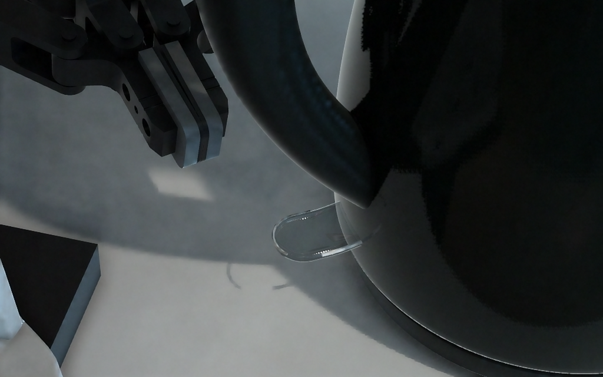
**Question:** Does the gap between the lens and pixel column 333, row 130 exceed 20cm?
1) No 2) Yes
**Answer:** 2)

**Question:** What is the distance between the camera and pixel column 96, row 100?
1) 22.2cm 2) 10.1cm 3) 48.7cm
**Answer:** 3)

**Question:** Report the depth value at pixel column 184, row 325.
1) 60.6cm 2) 40.8cm 3) 90.1cm
**Answer:** 2)

**Question:** Along the viewing direction, how far away is pixel column 340, row 78?
1) 19.2cm 2) 9.4cm 3) 39.1cm 4) 4.6cm
**Answer:** 3)

**Question:** distance camera pixel column 109, row 26
1) 39.2cm 2) 10.3cm 3) 20.1cm
**Answer:** 1)

**Question:** How far into the scene is pixel column 282, row 141, counting from the camera?
1) 107.6cm 2) 73.3cm 3) 50.0cm 4) 34.0cm
**Answer:** 4)

